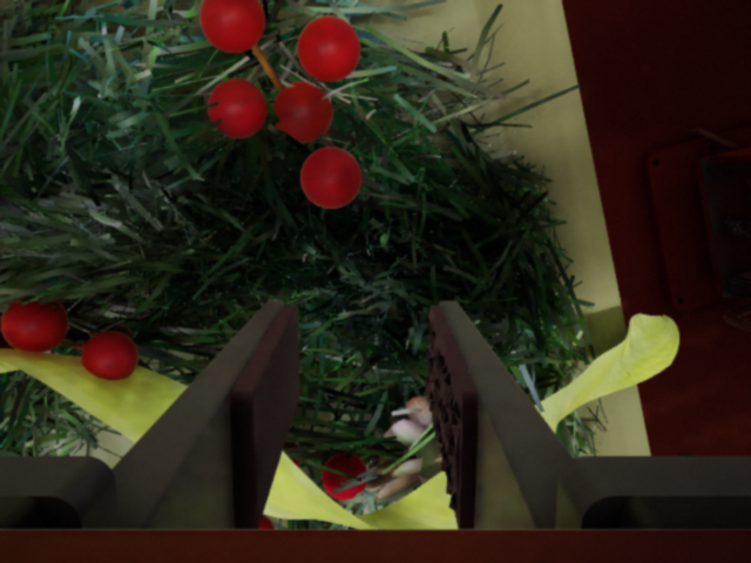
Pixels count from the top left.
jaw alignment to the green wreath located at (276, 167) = left by 1.0 inches / up by 1.4 inches
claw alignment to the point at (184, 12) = left by 1.8 inches / up by 3.0 inches
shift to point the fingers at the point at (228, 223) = left by 1.6 inches / up by 0.8 inches
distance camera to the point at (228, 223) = 8.2 inches
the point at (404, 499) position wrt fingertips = right by 0.4 inches / down by 1.8 inches / forward by 1.1 inches
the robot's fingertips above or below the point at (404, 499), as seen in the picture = above
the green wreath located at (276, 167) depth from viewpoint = 8.3 inches
